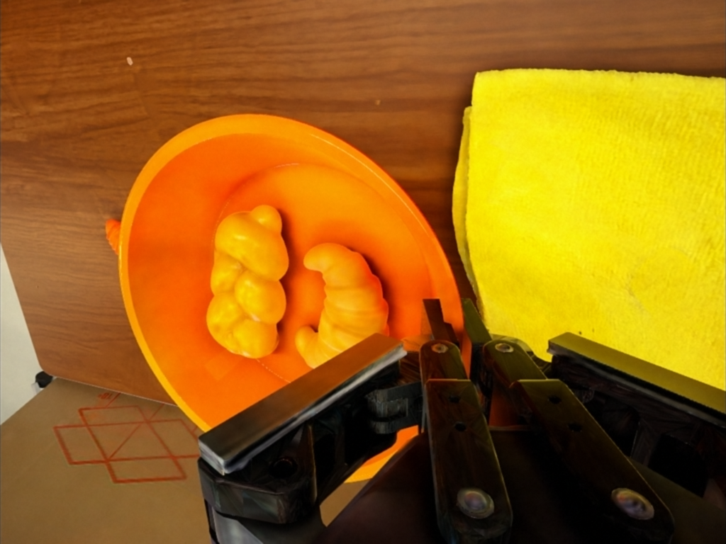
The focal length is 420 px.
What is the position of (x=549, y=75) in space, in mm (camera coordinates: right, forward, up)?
(79, 180, 84)

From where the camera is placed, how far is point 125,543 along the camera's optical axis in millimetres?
286

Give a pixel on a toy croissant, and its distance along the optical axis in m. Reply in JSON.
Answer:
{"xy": [354, 285], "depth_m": 0.180}

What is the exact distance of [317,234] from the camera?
20.0cm

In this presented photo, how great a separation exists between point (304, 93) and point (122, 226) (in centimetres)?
11.9

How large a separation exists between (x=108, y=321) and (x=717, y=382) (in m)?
0.412

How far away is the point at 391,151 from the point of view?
231mm

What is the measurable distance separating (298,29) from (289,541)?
234 mm

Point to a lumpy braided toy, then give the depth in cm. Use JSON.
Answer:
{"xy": [251, 262], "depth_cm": 19.0}

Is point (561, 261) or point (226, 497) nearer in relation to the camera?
point (226, 497)

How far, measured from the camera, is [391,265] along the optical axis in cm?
19.1

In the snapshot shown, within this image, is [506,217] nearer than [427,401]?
No

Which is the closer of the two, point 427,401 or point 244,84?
point 427,401

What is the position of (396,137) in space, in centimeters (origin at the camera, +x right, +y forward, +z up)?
(1.8, 22.7, 7.2)

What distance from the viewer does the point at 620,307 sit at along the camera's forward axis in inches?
7.88

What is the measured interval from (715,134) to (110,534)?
1.352 feet

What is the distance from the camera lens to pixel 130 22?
0.260 meters

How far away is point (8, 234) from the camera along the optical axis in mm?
366

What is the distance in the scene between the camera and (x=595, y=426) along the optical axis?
3.37 inches
